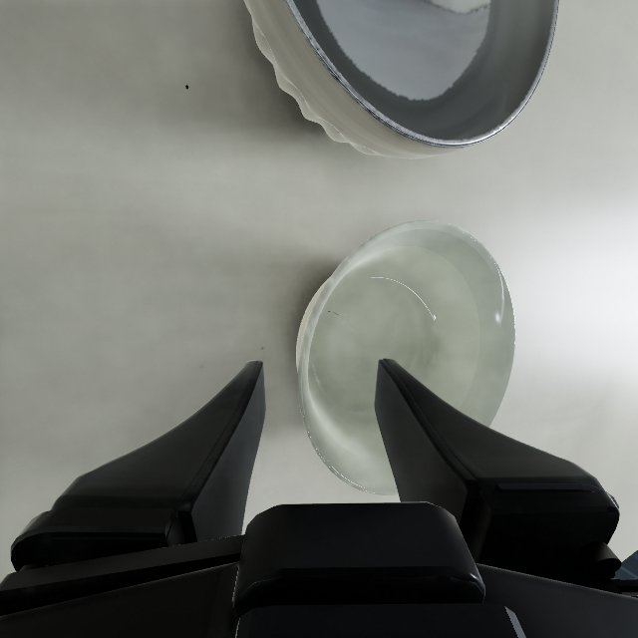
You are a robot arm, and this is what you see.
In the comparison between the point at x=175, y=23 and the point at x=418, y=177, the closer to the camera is the point at x=175, y=23.
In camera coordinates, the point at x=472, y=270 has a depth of 0.164 metres.
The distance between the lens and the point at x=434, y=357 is 0.200 metres.
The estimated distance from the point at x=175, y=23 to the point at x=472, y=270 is 0.173 metres.
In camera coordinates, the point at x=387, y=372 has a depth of 0.105 metres.
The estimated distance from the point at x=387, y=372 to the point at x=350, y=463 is 0.061 metres.
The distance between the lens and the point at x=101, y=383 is 0.137 metres.
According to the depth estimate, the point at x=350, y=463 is 0.143 metres from the camera.
